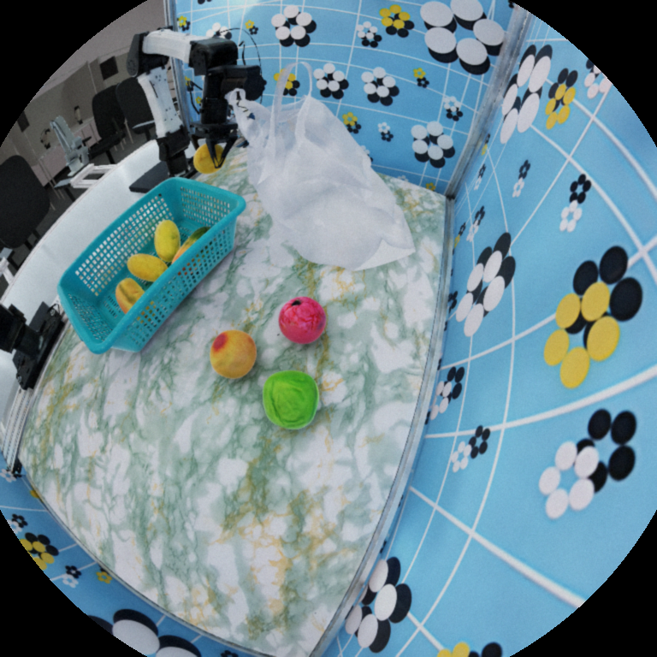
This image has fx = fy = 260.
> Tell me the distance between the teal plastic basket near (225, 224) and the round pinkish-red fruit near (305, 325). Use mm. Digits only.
210
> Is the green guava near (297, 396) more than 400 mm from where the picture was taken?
no
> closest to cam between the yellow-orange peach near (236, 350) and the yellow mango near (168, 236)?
yellow-orange peach
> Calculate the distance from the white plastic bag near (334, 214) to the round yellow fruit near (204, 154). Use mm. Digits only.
312
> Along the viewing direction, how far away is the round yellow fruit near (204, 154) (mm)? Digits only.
401
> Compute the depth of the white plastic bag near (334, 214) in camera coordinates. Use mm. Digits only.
400
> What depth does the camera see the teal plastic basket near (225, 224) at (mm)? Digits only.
365
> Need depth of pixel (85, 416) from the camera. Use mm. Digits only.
297
